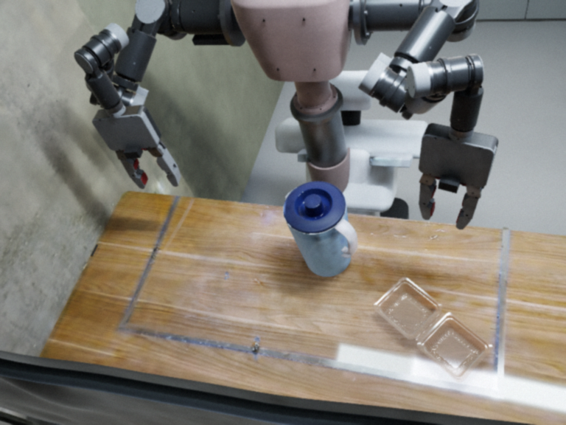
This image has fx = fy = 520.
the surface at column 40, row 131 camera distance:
1.48 m.
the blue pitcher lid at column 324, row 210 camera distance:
1.33 m.
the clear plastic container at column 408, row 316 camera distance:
1.38 m.
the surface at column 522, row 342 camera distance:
1.29 m.
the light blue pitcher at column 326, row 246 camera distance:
1.34 m.
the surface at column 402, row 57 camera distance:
1.15 m.
